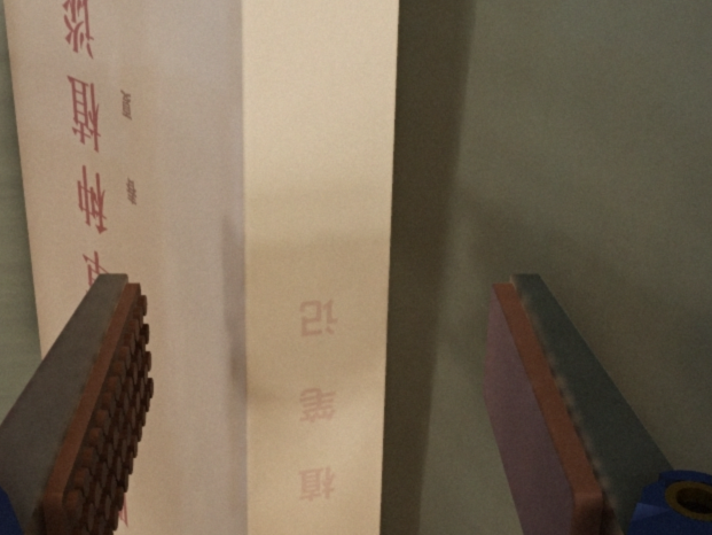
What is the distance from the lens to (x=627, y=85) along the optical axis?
6.14 inches

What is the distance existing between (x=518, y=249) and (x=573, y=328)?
0.165 feet

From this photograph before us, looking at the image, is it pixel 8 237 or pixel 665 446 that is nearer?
pixel 665 446

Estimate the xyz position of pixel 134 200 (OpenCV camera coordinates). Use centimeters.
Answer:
(-5.3, -1.6, 23.6)

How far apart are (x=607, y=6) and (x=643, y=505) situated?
3.60 inches

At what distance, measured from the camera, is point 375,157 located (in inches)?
6.66

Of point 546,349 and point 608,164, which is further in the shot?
point 608,164

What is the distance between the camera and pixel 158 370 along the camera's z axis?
24.5 cm

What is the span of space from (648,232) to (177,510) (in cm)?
15.1

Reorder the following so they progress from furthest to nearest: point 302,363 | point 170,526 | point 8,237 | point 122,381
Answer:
point 8,237
point 170,526
point 302,363
point 122,381

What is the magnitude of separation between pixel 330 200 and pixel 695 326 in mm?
62

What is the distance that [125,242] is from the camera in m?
0.247

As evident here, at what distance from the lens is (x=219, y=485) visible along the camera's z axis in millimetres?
213

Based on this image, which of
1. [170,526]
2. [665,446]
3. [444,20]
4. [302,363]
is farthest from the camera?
[170,526]

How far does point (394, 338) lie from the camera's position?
9.35 inches

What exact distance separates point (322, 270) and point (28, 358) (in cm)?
17.3

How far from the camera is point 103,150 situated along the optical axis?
24.6cm

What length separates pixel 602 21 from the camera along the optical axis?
0.528 ft

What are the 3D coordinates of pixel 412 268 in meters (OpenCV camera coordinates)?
(0.013, 0.000, 0.228)

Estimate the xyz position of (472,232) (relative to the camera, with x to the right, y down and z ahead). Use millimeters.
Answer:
(23, -7, 201)

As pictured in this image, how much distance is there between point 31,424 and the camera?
0.370 ft

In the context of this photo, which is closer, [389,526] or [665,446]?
[665,446]

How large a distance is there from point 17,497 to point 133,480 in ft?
0.612
